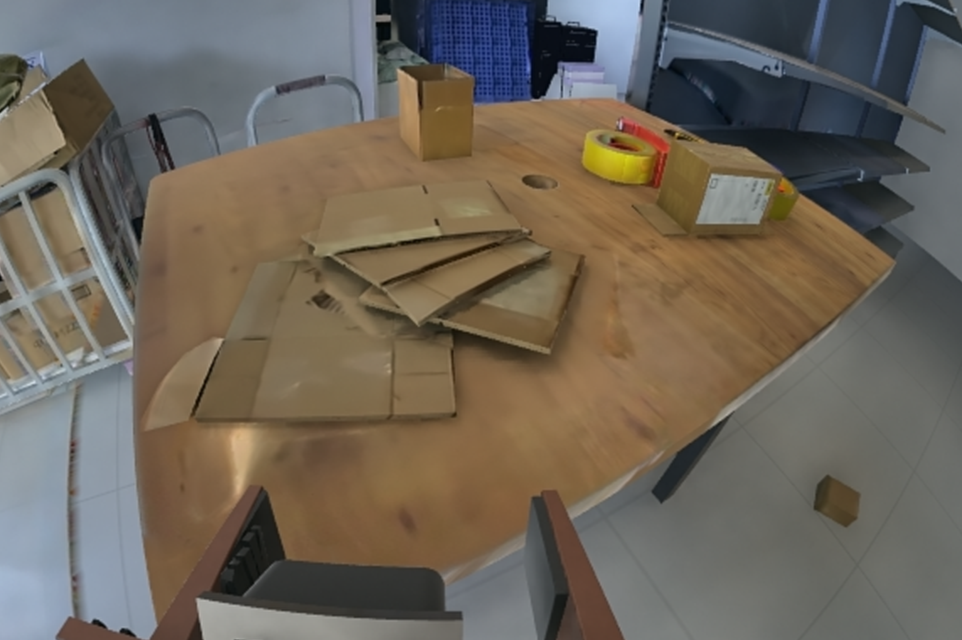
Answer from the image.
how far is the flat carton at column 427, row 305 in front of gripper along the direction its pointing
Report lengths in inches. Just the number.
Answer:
10.1
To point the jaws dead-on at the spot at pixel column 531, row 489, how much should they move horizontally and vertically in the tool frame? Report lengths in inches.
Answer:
2.7 right, 3.7 down
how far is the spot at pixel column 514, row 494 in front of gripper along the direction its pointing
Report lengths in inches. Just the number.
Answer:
5.4
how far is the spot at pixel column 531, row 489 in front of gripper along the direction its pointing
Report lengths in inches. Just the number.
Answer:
5.5
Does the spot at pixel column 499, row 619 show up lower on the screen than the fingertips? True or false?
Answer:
True.
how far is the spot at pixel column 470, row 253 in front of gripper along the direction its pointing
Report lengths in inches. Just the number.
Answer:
13.1
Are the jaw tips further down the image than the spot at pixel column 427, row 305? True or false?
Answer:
True.
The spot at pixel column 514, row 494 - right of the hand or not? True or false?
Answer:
True.
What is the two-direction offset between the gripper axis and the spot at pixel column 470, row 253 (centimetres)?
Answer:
3.9 right, 2.5 up
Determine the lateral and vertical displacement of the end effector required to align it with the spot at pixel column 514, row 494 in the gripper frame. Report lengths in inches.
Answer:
2.3 right, 3.7 down
